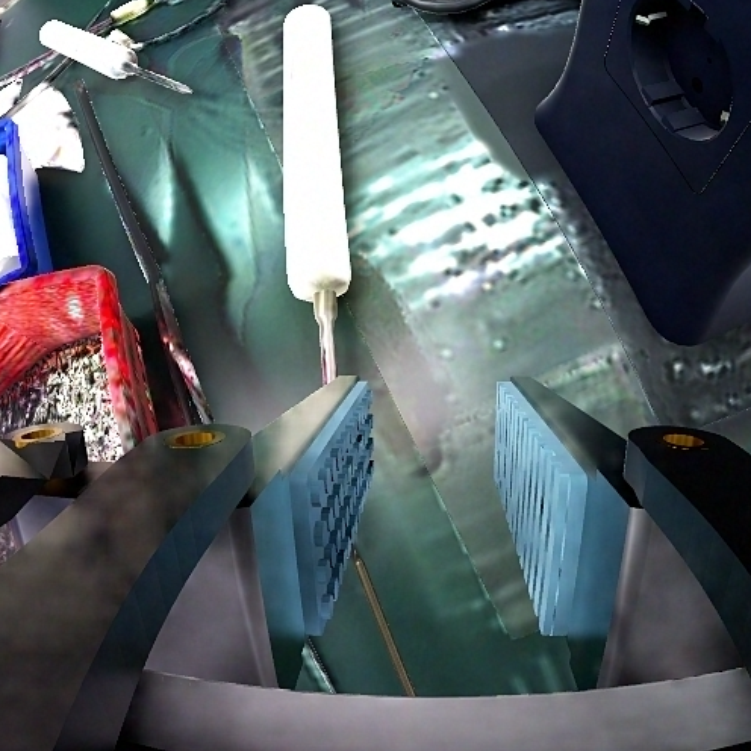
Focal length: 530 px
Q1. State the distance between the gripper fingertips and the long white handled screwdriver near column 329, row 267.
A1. 6.8cm

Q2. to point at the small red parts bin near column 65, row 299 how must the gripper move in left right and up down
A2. Left 11.9cm / up 3.3cm

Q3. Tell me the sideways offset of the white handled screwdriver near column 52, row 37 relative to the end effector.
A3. Left 21.6cm

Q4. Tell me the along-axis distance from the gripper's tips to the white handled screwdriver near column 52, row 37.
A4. 12.9cm

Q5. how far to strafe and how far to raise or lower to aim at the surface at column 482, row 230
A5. Right 1.6cm / up 5.0cm

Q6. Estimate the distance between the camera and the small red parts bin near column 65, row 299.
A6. 14.5cm

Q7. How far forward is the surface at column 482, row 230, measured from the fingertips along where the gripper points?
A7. 6.6cm

